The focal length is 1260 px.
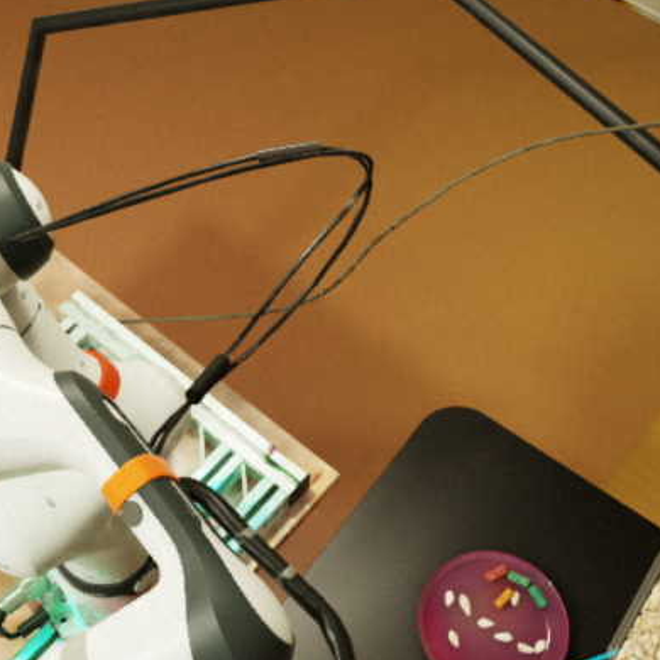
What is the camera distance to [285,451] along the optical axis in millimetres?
1696

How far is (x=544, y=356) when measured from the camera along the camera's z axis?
2650mm

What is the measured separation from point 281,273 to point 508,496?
1.107 metres

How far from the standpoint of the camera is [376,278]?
2730 millimetres

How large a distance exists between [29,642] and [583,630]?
689mm

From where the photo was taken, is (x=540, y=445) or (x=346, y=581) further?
(x=540, y=445)

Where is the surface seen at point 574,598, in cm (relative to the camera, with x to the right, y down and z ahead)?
(31.2, 34.2, 166.6)

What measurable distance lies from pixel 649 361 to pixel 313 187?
2.675 ft

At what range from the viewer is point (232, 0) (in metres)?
1.520

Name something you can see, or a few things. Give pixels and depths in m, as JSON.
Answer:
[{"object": "purple plate", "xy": [483, 647], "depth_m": 1.625}]

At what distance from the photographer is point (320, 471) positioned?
5.522 ft

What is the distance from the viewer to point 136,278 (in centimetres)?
270.6

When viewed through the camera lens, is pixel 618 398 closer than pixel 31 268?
No

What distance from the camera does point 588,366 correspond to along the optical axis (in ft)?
8.668

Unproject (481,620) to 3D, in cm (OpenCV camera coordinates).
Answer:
(19.0, 36.5, 163.8)

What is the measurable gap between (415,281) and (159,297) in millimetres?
549

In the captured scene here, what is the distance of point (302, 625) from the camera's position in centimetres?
163.2

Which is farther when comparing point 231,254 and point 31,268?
point 231,254
